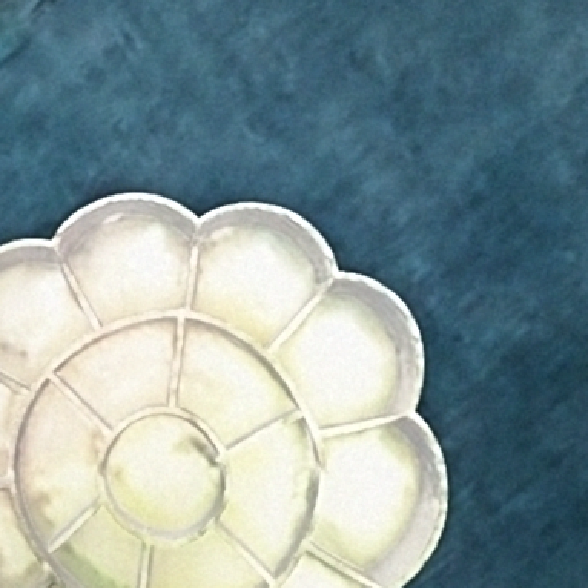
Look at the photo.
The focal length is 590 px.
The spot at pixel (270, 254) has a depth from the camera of 200 mm.
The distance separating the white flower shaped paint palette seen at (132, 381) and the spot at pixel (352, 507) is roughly 81 mm.
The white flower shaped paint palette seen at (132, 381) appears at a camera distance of 188 mm.
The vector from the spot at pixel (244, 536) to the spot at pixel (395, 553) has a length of 47 mm.
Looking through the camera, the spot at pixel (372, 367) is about 203 mm away.
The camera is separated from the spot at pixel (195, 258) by 190 mm.
